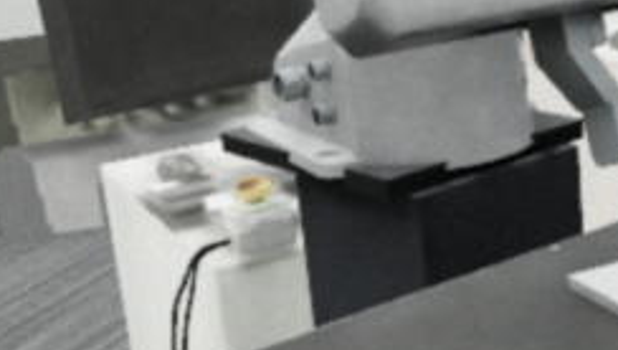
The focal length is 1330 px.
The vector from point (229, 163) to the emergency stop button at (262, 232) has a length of 0.4 m.
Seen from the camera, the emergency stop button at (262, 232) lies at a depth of 1.5 m.
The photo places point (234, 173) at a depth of 1.7 m.
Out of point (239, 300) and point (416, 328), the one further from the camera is point (239, 300).
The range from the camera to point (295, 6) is 1.6 m.
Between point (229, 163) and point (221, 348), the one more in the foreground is point (221, 348).
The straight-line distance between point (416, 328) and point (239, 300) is 0.9 m.
